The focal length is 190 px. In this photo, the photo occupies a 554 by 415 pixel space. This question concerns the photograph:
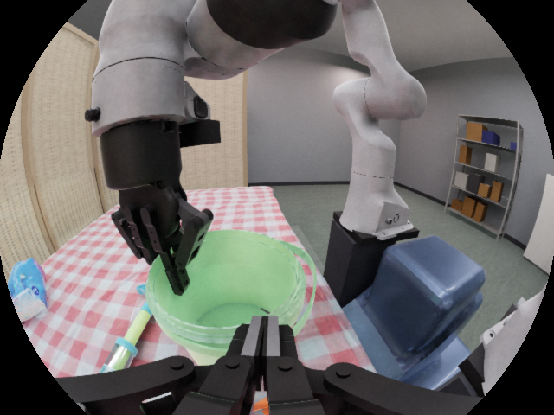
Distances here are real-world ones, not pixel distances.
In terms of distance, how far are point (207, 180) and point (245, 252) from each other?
40.98 inches

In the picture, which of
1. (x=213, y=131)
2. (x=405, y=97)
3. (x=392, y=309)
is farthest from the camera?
(x=392, y=309)

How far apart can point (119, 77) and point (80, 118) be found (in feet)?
3.680

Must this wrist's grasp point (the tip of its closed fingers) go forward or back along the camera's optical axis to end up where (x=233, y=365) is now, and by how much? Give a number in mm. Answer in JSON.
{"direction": "back", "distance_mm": 38}

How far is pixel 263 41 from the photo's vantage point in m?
0.099

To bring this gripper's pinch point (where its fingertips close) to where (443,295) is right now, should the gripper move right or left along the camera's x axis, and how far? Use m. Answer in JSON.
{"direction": "right", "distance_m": 0.272}

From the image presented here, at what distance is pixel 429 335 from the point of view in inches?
8.37

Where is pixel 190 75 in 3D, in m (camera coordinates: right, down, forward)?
(-0.097, -0.148, 0.167)

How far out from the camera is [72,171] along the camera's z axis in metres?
0.554

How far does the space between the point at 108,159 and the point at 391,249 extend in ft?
1.497

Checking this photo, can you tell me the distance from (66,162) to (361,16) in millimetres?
1228

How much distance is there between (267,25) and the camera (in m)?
0.080

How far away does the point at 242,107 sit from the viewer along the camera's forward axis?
3.697 feet

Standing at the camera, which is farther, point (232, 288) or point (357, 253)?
point (357, 253)

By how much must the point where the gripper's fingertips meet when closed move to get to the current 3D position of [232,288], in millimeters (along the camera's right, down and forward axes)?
(-56, 46, 164)

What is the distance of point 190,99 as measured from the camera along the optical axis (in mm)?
149

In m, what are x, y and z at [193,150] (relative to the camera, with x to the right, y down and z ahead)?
(-0.503, -0.342, 1.058)

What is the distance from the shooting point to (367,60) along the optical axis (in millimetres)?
303

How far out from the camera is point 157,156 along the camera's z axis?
12.1 centimetres

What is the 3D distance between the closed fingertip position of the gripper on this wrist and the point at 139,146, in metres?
0.144

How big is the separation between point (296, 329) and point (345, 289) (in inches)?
17.18

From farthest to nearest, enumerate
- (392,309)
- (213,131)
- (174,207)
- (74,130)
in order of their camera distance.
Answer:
(74,130), (392,309), (213,131), (174,207)

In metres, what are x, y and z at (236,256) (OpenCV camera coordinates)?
(-0.050, 0.061, 0.233)

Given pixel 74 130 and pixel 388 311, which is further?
pixel 74 130

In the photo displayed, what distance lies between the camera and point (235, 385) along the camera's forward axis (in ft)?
0.126

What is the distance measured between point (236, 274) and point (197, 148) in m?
1.031
